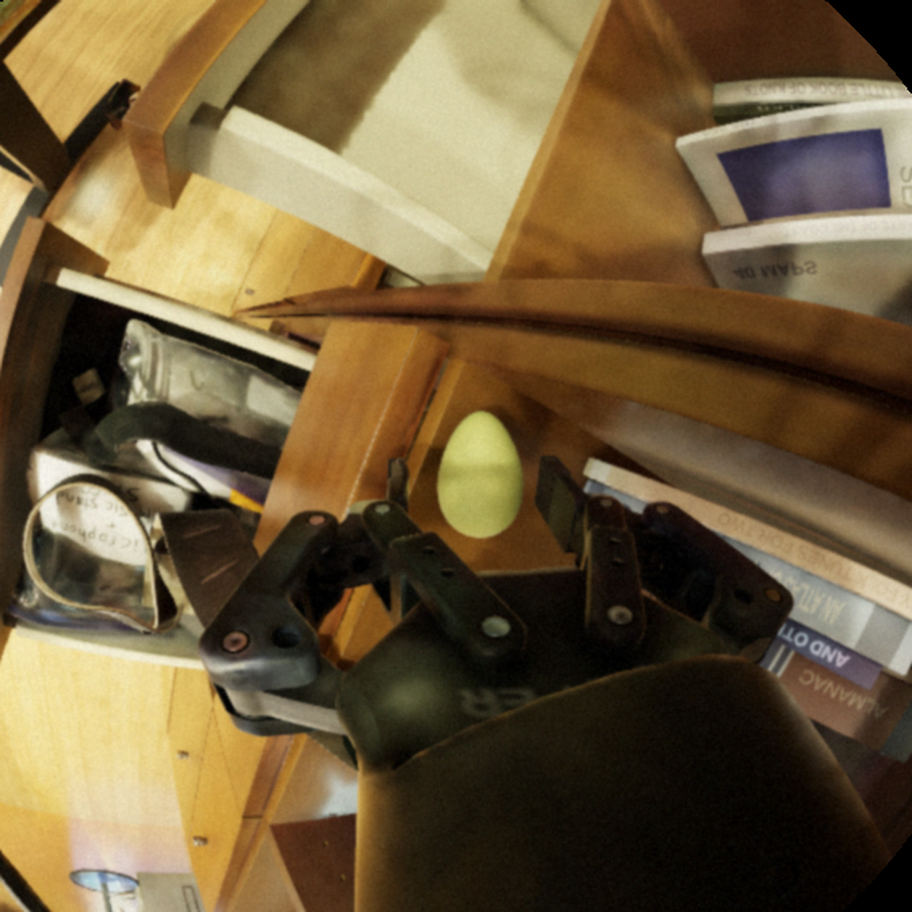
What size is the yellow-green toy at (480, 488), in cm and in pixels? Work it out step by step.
Actual span ≈ 5.1 cm
Opposite edges: (480, 411), (480, 537)
Span in the image = 537 - 411 = 126 px
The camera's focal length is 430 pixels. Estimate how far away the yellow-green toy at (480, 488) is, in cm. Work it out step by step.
Depth = focal length × actual span / span in the image = 430 × 5.1 / 126 = 17.4 cm
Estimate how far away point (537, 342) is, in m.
0.145
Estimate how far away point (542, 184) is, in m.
0.167
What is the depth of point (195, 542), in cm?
23.4
